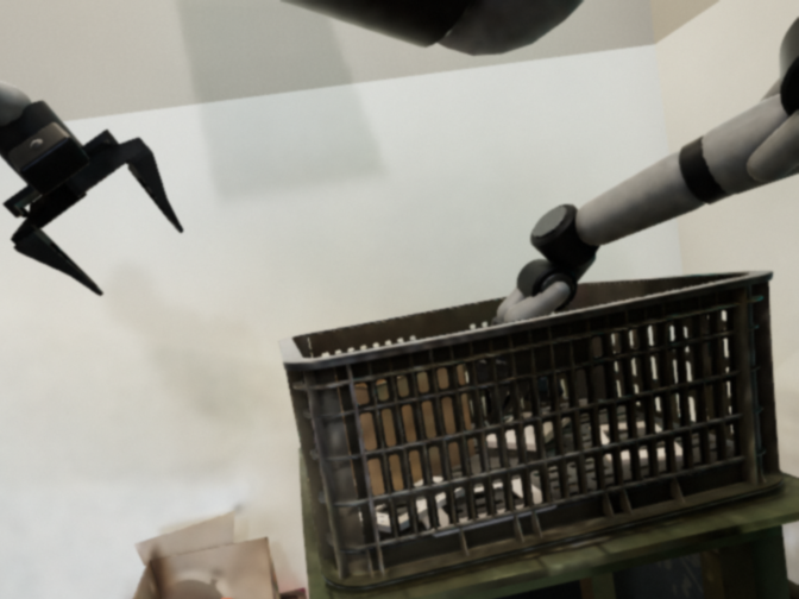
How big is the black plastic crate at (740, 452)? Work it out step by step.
True size ≈ 45.6 cm
Edges: (304, 467), (773, 379)
Size in pixels = sqrt((773 - 304)^2 + (467 - 379)^2) = 477 px
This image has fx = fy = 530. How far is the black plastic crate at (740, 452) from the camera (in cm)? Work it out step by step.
Distance = focal length * true size / size in pixels = 530 * 45.6 / 477 = 50.7 cm
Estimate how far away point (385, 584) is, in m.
0.454
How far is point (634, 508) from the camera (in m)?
0.497
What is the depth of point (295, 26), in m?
0.910
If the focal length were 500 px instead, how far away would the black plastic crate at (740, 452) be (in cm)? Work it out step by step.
Distance = focal length * true size / size in pixels = 500 * 45.6 / 477 = 47.8 cm
